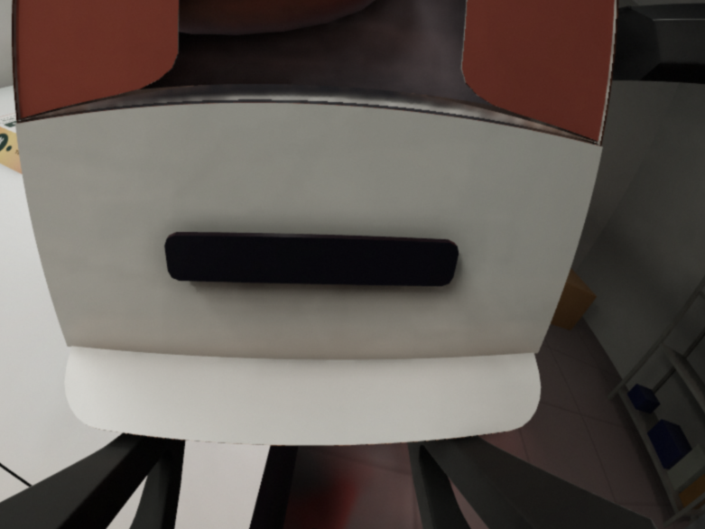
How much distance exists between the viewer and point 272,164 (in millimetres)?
63

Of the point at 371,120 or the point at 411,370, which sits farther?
the point at 411,370

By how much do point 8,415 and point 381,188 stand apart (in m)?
0.28

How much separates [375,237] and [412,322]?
23 mm

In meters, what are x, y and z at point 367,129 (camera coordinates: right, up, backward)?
(0.003, 0.022, -0.062)

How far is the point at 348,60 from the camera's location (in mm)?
80

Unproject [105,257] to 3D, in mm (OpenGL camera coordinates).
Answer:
(-48, 2, -66)

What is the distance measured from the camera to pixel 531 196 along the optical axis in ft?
0.23

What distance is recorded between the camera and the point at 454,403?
0.08 meters

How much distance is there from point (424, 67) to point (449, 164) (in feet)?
0.11

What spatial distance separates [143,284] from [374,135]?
0.05 m

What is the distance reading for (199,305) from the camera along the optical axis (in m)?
0.07

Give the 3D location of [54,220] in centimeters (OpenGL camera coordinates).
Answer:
(-5.8, 0.9, -6.1)

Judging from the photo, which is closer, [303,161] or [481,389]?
[303,161]

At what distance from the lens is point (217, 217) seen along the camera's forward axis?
6.6cm

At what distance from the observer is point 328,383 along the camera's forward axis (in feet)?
0.26

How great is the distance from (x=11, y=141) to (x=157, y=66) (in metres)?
0.59

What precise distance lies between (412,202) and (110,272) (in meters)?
0.06

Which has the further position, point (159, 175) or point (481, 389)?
point (481, 389)

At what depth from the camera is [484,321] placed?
3.31 inches

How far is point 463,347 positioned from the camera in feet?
0.28
